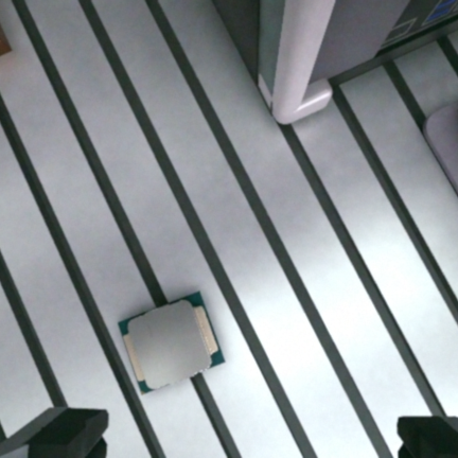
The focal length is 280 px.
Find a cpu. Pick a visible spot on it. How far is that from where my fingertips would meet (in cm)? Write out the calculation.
Where the fingertips would meet: pixel (251, 435), depth ≈ 7.7 cm
Cpu: pixel (186, 332), depth ≈ 16.7 cm
Forward = object depth - fingertip depth = 16.7 - 7.7 = 9.0 cm
Right of the fingertips ≈ -3.9 cm
Down from the fingertips ≈ 0.4 cm
Distance = sqrt(forward^2 + right^2 + down^2) = sqrt(9.0^2 + (-3.9)^2 + 0.4^2) = 9.8 cm
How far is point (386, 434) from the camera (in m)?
0.168
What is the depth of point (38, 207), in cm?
18.0
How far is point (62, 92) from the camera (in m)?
0.193
